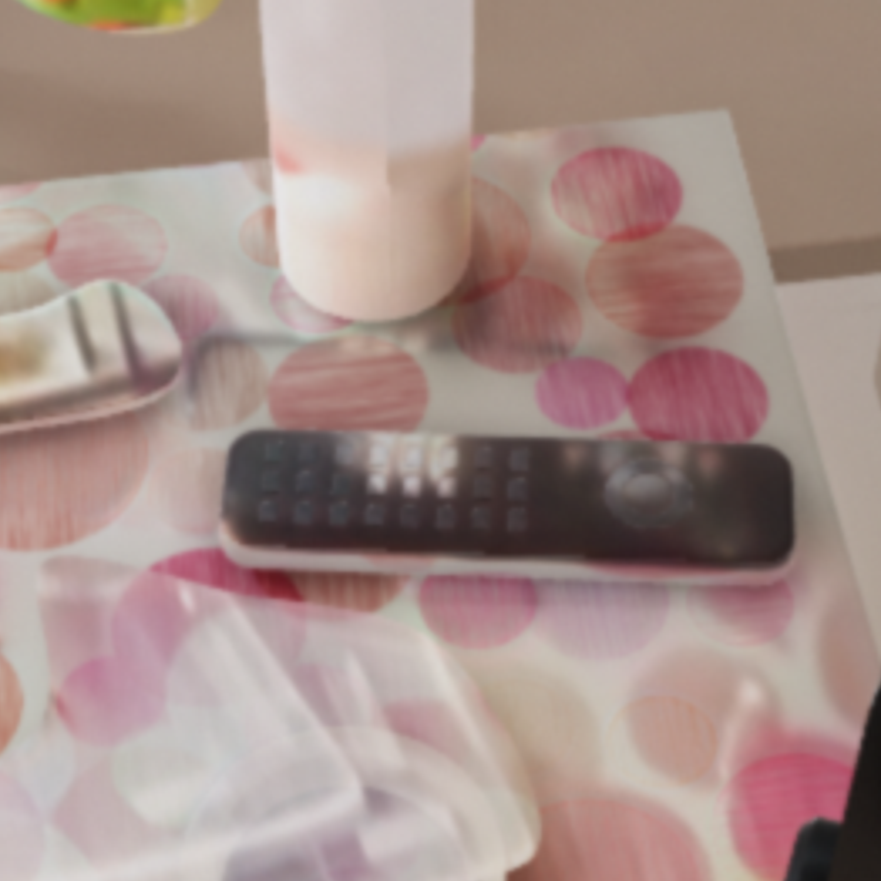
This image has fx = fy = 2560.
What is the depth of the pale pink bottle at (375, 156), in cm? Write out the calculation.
Real size ≈ 6.9 cm
Edge pixels: (273, 156), (469, 156)
Size in pixels = 469 - 273 = 196 px
Depth = focal length · real size / size in pixels = 2560 · 6.9 / 196 = 90.1 cm
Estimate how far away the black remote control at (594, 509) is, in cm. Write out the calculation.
Real size ≈ 19.3 cm
Edge pixels: (222, 498), (796, 515)
Size in pixels = √((796 - 222)² + (515 - 498)²) = 574 px
Depth = focal length · real size / size in pixels = 2560 · 19.3 / 574 = 86.1 cm
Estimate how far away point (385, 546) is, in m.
0.86
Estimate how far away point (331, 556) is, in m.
0.86
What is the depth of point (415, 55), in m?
0.83
